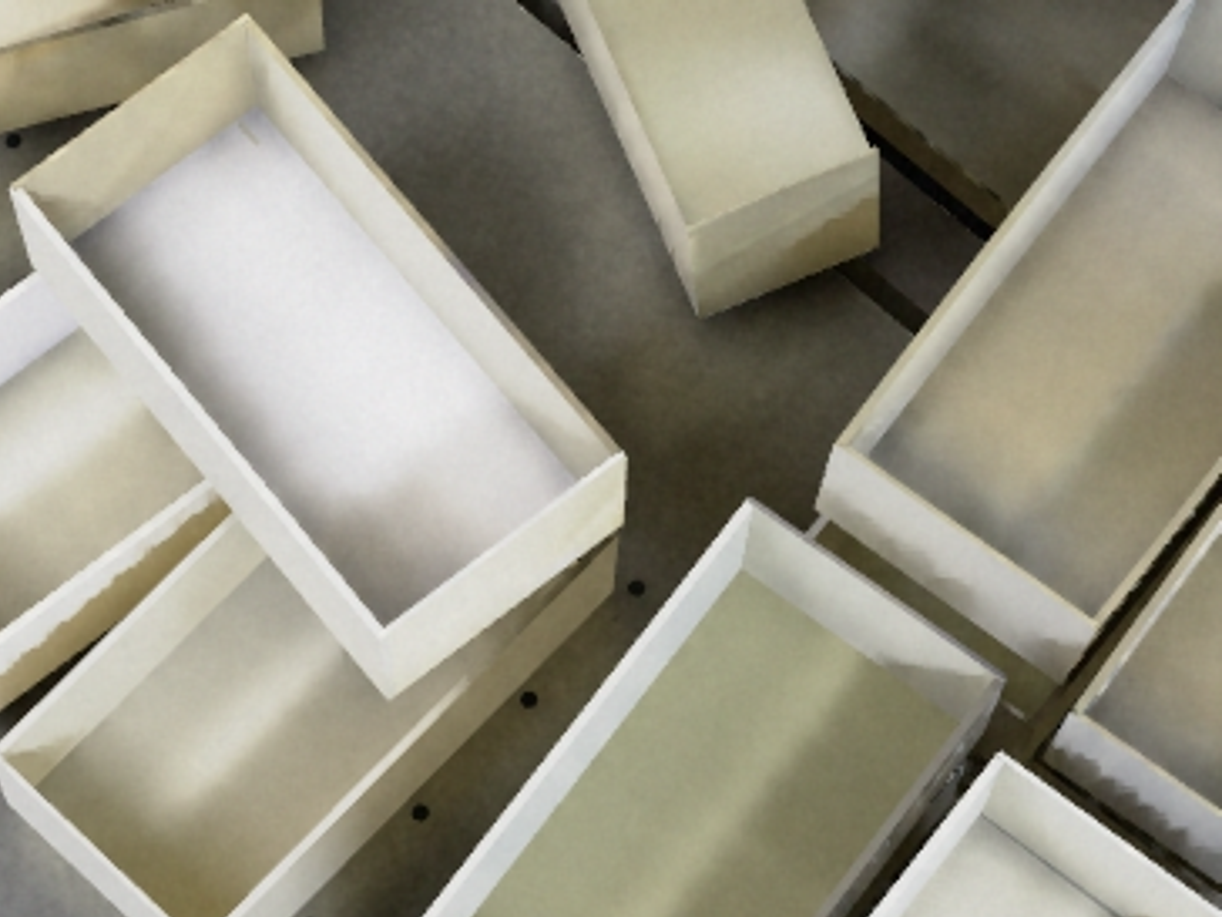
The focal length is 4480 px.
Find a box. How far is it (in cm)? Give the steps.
Pixel: (196, 277)
Edge pixels: (120, 106), (523, 598)
Size in the image = sqrt((523 - 120)^2 + (598 - 106)^2) = 636 px
Actual size: about 16.4 cm
Distance from the camera = focal length * actual size / size in the image = 4480 * 16.4 / 636 = 115.5 cm
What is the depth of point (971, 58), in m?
1.241
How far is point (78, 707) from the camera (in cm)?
117.3
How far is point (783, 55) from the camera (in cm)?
115.9
